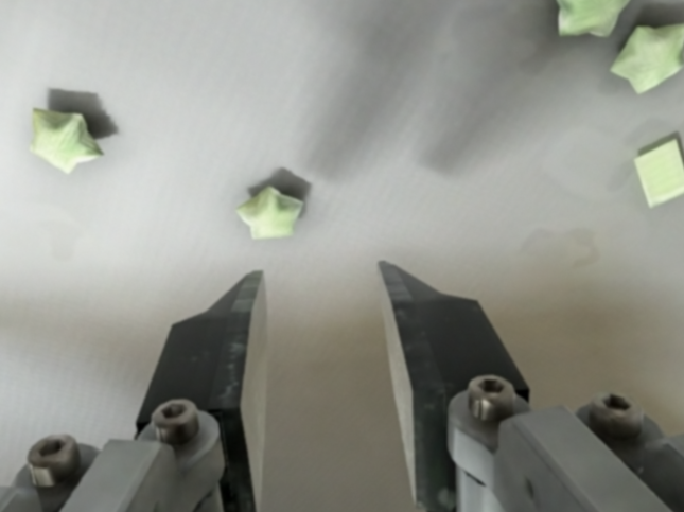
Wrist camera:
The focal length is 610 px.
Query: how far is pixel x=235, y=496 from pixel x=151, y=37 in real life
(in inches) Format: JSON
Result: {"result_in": 4}
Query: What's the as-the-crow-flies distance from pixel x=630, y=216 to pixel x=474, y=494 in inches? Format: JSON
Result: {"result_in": 5}
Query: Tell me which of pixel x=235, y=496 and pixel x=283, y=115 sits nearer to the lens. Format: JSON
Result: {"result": "pixel x=235, y=496"}
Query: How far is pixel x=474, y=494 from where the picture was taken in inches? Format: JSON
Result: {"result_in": 3}
